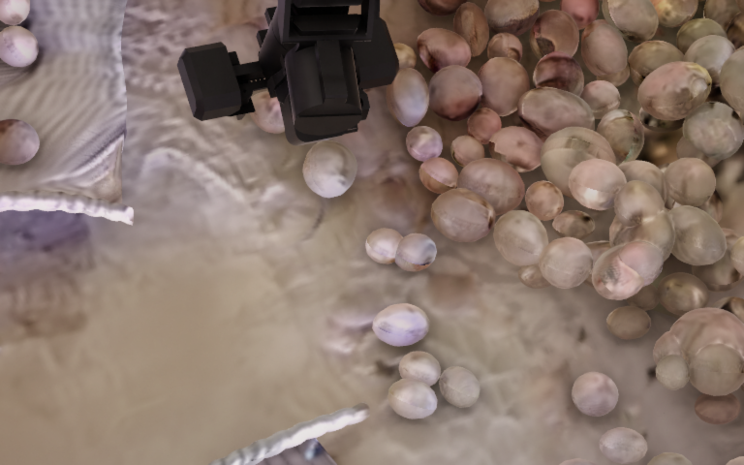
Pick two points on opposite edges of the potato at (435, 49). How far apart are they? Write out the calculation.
True size ≈ 4.5 cm
Endpoints: (418, 54), (466, 43)
Size in pixels = √((466 − 418)² + (54 − 43)²) = 49 px
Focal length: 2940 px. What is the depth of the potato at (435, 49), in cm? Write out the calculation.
Distance from the camera = focal length × true size ÷ size in pixels = 2940 × 4.5 ÷ 49 = 270.0 cm
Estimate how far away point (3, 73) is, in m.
2.573
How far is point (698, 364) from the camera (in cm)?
253.8
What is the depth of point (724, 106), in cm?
263.6
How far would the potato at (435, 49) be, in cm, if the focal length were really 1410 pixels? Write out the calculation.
Distance from the camera = focal length × true size ÷ size in pixels = 1410 × 4.5 ÷ 49 = 129.5 cm
